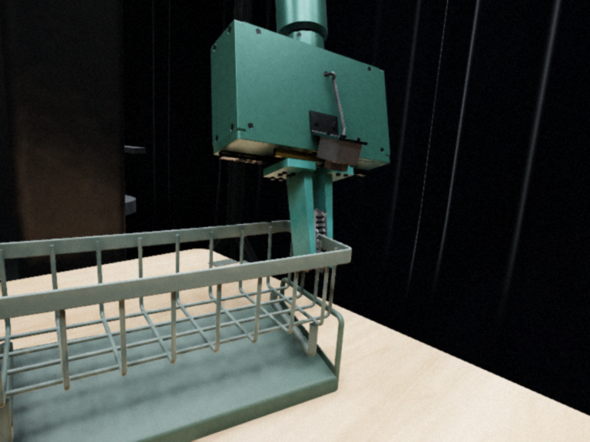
What's the depth of the spot at pixel (x=216, y=60) in this frame? Use a full sentence.
=> Looking through the camera, the spot at pixel (x=216, y=60) is about 12.1 inches away.
Quick one: depth of the spot at pixel (x=8, y=59)? Use a full sentence.
=> The z-distance from the camera to the spot at pixel (x=8, y=59) is 18.1 inches.
Depth to the spot at pixel (x=579, y=423), please. Use a full sentence.
=> The depth of the spot at pixel (x=579, y=423) is 11.6 inches.
Can you tell me whether the spot at pixel (x=430, y=1) or the spot at pixel (x=331, y=367) is closer to the camera? Use a full sentence.
=> Looking at the spot at pixel (x=430, y=1) and the spot at pixel (x=331, y=367), what sits nearer the lens is the spot at pixel (x=331, y=367).
Compare the depth of the spot at pixel (x=468, y=87) and the spot at pixel (x=406, y=38); which is closer to the camera? Use a full sentence.
=> Between the spot at pixel (x=468, y=87) and the spot at pixel (x=406, y=38), the lens is nearest to the spot at pixel (x=468, y=87).
